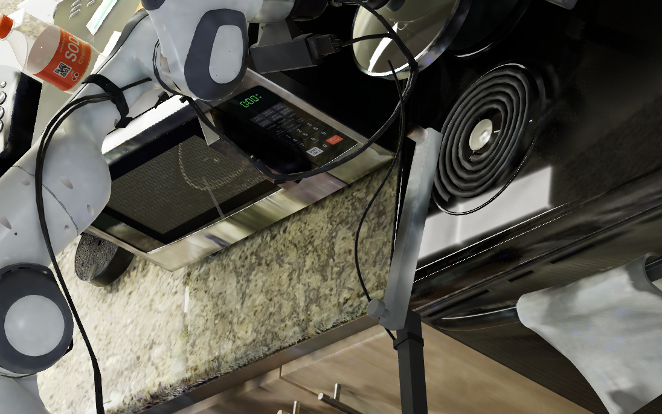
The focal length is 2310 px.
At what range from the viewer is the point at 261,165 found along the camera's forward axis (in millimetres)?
2810

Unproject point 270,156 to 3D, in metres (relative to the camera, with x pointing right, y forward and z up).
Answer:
(-0.079, 3.028, 0.066)

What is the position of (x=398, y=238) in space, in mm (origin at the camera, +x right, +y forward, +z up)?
(75, 2573, -35)

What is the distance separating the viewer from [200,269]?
10.956 ft

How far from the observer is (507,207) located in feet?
9.040

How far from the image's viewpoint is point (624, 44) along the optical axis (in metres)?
2.716

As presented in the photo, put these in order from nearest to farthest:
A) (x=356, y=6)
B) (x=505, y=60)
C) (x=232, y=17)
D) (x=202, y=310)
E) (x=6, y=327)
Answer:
(x=6, y=327) < (x=232, y=17) < (x=505, y=60) < (x=356, y=6) < (x=202, y=310)

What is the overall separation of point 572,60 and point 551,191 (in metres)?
0.179

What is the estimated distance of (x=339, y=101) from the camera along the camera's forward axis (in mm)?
2999

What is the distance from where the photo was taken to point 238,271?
3.261 m

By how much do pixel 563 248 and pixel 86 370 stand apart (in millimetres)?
1013

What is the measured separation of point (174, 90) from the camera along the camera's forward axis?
275.3 centimetres

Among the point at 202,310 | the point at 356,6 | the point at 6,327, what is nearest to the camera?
the point at 6,327

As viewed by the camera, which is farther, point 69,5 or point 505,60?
point 69,5

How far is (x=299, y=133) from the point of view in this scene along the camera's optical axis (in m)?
3.011

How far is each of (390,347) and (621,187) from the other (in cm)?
64.8

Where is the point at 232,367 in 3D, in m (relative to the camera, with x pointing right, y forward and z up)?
(-0.136, 3.198, -0.222)

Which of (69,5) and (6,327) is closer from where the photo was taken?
(6,327)

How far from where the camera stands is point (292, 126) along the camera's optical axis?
299.9 cm

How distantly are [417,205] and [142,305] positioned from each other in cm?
93.3

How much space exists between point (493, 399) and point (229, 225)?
450 millimetres

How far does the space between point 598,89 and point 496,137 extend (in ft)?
0.547

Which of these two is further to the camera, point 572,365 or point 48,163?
point 572,365
